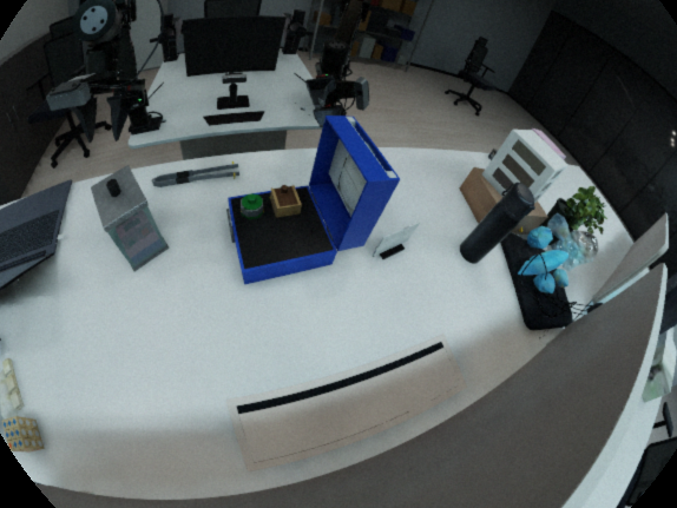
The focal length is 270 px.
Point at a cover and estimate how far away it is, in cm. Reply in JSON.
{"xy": [122, 186], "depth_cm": 34.4}
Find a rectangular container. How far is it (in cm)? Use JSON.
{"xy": [132, 232], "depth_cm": 35.4}
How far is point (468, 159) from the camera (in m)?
0.898
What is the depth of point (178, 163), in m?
0.578
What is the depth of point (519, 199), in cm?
43.9
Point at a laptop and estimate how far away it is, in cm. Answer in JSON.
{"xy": [44, 229], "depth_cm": 35.5}
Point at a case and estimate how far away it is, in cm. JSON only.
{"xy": [269, 252], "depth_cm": 44.6}
